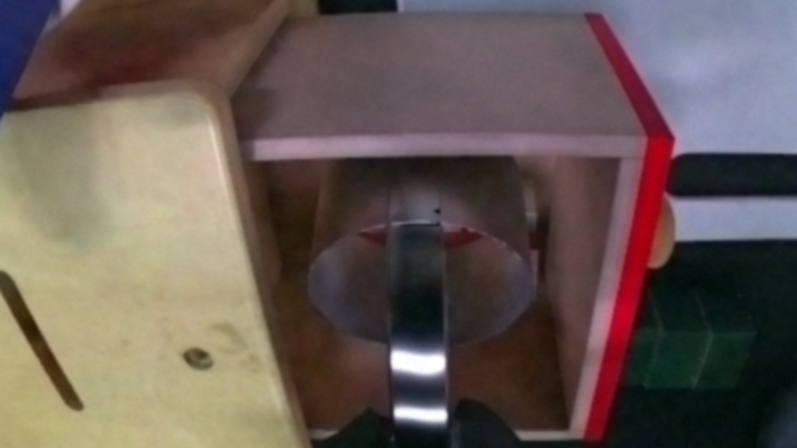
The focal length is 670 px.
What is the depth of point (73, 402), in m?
0.191
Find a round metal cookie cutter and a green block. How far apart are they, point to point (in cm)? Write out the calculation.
Round metal cookie cutter: pixel (344, 282), depth ~ 18.4 cm
Green block: pixel (677, 328), depth ~ 26.8 cm
Difference across the image ~ 12.6 cm
Depth difference = 26.8 - 18.4 = 8.4 cm
Straight-line distance = sqrt(difference across the image**2 + depth difference**2) = sqrt(12.6**2 + 8.4**2) = 15.1 cm
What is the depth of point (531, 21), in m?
0.198
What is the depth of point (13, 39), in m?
0.095
